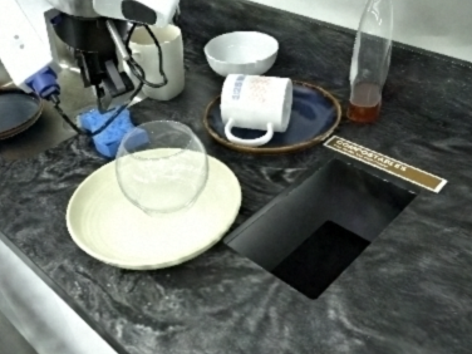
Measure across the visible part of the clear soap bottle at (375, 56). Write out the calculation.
Physical size ~ 5.9 cm
Endpoints: (352, 53), (390, 59)
Size in pixels = sqrt((390 - 352)**2 + (59 - 53)**2) = 38 px
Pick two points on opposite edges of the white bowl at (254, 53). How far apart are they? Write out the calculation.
Physical size ~ 14.0 cm
Endpoints: (206, 56), (277, 51)
Size in pixels = sqrt((277 - 206)**2 + (56 - 51)**2) = 71 px
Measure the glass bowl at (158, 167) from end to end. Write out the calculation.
Physical size ~ 13.0 cm
Endpoints: (161, 120), (161, 218)
Size in pixels = 218 - 120 = 98 px
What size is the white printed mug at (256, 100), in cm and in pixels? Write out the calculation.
Physical size ~ 11.0 cm
Endpoints: (256, 75), (256, 146)
Size in pixels = 146 - 75 = 71 px
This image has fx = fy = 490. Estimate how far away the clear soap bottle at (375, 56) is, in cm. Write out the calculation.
Depth = focal length * physical size / size in pixels = 490 * 5.9 / 38 = 76.1 cm
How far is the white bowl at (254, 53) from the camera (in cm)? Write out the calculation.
Depth = focal length * physical size / size in pixels = 490 * 14.0 / 71 = 96.6 cm
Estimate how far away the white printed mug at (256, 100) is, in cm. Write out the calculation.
Depth = focal length * physical size / size in pixels = 490 * 11.0 / 71 = 75.9 cm
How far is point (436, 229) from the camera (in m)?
0.622
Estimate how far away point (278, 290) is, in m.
0.565
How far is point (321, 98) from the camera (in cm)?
83.5
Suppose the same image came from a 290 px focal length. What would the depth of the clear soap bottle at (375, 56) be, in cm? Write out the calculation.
Depth = focal length * physical size / size in pixels = 290 * 5.9 / 38 = 45.0 cm
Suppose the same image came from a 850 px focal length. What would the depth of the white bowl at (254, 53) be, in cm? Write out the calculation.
Depth = focal length * physical size / size in pixels = 850 * 14.0 / 71 = 167.6 cm
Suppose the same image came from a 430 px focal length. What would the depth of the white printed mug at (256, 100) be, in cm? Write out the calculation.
Depth = focal length * physical size / size in pixels = 430 * 11.0 / 71 = 66.6 cm
